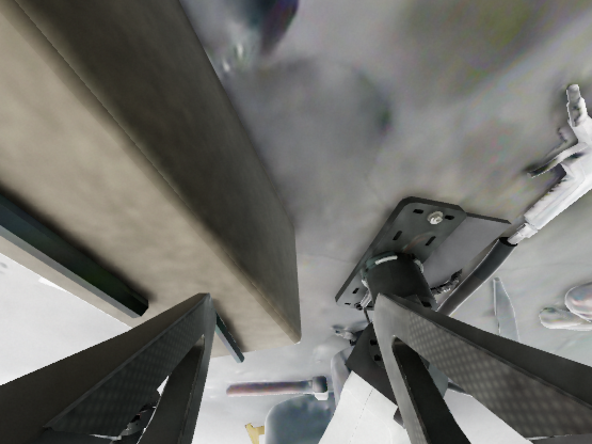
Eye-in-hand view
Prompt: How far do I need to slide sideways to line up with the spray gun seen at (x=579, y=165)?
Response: right by 25.9 cm

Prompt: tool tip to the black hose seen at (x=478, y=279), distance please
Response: 35.2 cm

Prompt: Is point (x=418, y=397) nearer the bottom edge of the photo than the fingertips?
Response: yes

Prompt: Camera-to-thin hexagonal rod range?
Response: 17.9 cm

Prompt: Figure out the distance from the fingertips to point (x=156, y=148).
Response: 7.8 cm

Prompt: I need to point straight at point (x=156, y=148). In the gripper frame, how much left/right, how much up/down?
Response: left by 5.1 cm / up by 5.3 cm

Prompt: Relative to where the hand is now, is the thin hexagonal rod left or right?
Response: left

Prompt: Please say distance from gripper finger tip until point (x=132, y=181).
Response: 7.7 cm

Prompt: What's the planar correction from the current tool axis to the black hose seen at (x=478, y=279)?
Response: right by 25.8 cm / down by 11.8 cm

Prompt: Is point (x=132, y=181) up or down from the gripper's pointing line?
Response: up

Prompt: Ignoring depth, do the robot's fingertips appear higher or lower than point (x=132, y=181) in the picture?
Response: lower

